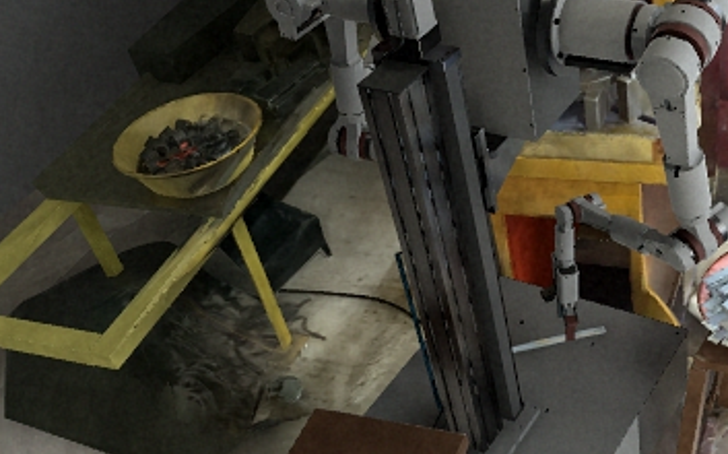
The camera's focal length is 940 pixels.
<question>Check which of the spot at (489, 417) and the spot at (168, 153) is farther from the camera.
A. the spot at (168, 153) B. the spot at (489, 417)</question>
<answer>A</answer>
<question>Check which of the spot at (291, 401) and the spot at (625, 409) is farther from the camera.
A. the spot at (291, 401) B. the spot at (625, 409)</question>
<answer>A</answer>
<question>Check which of the spot at (545, 368) and the spot at (118, 147) is farther from the camera.
A. the spot at (118, 147) B. the spot at (545, 368)</question>
<answer>A</answer>
<question>Estimate how far from the lens the spot at (190, 174) is.
A. 2.49 m B. 3.88 m</question>
<answer>A</answer>
<question>Roughly how far is the spot at (168, 153) from the spot at (545, 368) in the actual scene?
A. 0.26 m B. 0.12 m C. 1.19 m D. 0.55 m</question>
<answer>C</answer>
<question>how far between the spot at (625, 409) and the spot at (489, 417)
A. 0.15 m B. 0.10 m C. 0.30 m D. 0.21 m</question>
<answer>C</answer>
